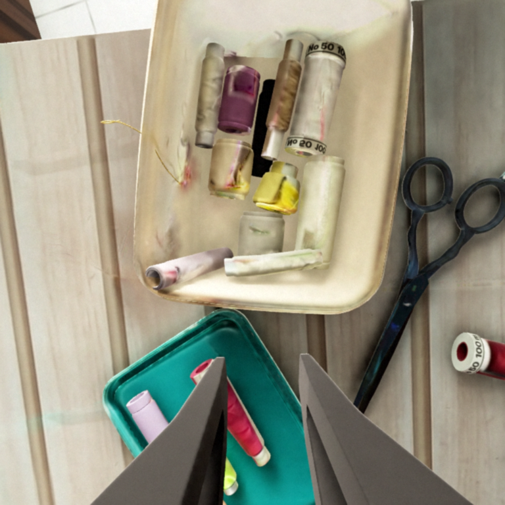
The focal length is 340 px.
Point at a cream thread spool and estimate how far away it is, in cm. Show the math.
Location: (320, 216)
Endpoints: (300, 209), (338, 214)
Size in pixels = sqrt((338 - 300)**2 + (214 - 209)**2) = 38 px
Physical size ~ 1.9 cm
Distance = focal length * physical size / size in pixels = 340 * 1.9 / 38 = 17.0 cm
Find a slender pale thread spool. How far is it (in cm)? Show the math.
Location: (307, 260)
Endpoints: (224, 268), (322, 258)
Size in pixels = sqrt((322 - 224)**2 + (268 - 258)**2) = 99 px
Physical size ~ 4.5 cm
Distance = focal length * physical size / size in pixels = 340 * 4.5 / 99 = 15.5 cm
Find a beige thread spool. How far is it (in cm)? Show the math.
Location: (229, 167)
Endpoints: (227, 198), (234, 139)
Size in pixels = sqrt((234 - 227)**2 + (198 - 139)**2) = 59 px
Physical size ~ 2.8 cm
Distance = focal length * physical size / size in pixels = 340 * 2.8 / 59 = 16.1 cm
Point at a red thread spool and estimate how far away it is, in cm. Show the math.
Location: (468, 348)
Endpoints: (476, 373), (483, 338)
Size in pixels = sqrt((483 - 476)**2 + (373 - 338)**2) = 36 px
Physical size ~ 1.8 cm
Distance = focal length * physical size / size in pixels = 340 * 1.8 / 36 = 17.0 cm
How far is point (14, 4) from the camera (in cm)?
83.0
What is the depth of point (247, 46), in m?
0.172
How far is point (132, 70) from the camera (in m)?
0.183
